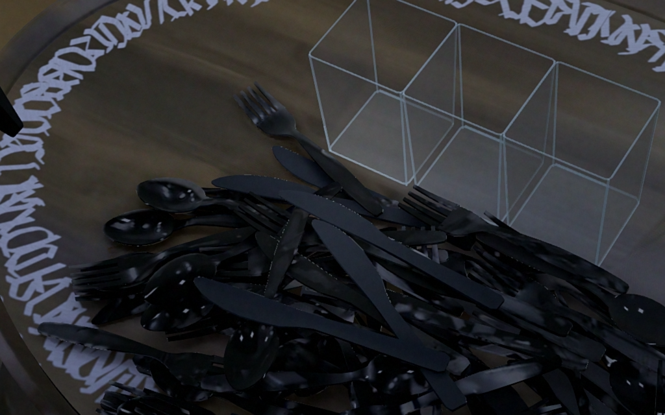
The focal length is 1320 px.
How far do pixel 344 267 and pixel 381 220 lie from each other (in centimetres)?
8.1

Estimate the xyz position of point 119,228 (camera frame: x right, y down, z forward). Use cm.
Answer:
(-15.0, 1.5, 93.0)

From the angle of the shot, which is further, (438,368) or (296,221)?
(296,221)

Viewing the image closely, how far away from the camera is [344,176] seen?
93.0cm

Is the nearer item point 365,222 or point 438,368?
point 438,368

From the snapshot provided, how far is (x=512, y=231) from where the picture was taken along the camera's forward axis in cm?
86.2

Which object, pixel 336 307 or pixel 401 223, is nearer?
pixel 336 307

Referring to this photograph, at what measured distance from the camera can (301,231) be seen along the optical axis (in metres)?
0.86

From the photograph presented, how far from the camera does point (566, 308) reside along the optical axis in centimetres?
82.8

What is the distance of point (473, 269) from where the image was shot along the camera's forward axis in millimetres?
848

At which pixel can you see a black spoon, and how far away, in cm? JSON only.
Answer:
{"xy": [247, 347], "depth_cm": 81.3}

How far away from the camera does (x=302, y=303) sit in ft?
2.75

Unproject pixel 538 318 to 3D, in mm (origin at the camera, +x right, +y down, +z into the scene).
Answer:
(127, 68, 811)

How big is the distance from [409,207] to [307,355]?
0.509 ft

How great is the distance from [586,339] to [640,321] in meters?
0.05

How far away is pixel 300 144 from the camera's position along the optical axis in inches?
37.55

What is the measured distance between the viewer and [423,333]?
80.5 cm

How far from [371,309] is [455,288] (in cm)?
5.5
